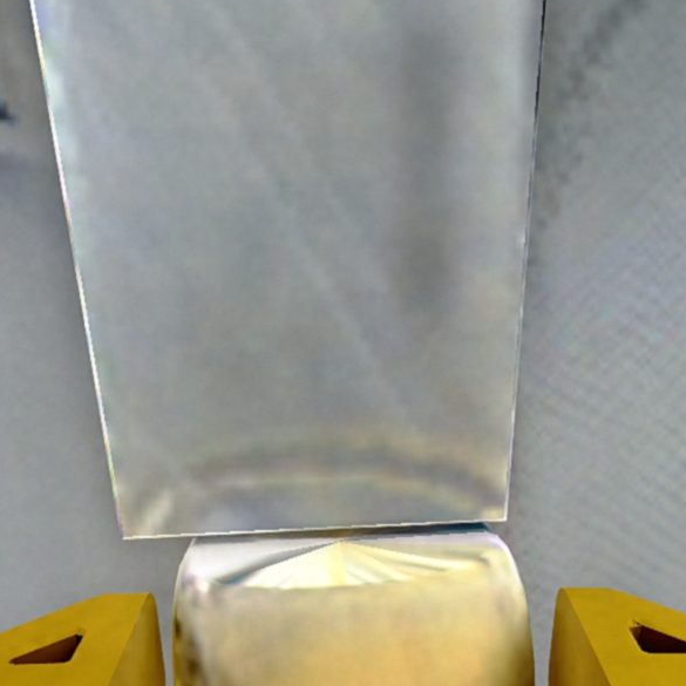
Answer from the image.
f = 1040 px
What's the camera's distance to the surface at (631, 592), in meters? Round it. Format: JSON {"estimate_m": 0.16}
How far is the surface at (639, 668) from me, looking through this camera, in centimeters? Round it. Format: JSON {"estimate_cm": 8}
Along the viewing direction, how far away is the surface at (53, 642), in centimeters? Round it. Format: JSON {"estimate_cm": 8}
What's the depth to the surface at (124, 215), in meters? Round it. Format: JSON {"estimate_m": 0.09}
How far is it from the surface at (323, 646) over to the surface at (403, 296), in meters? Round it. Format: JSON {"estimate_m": 0.03}
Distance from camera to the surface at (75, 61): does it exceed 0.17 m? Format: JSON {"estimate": false}
